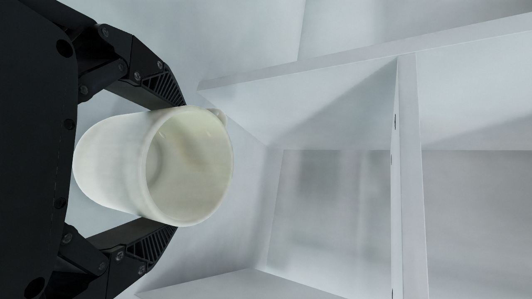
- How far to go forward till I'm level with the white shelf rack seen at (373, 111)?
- 0.094 m
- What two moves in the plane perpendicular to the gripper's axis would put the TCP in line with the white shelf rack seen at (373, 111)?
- 0.213 m right, then 0.069 m up
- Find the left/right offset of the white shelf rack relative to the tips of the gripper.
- 0.213 m right
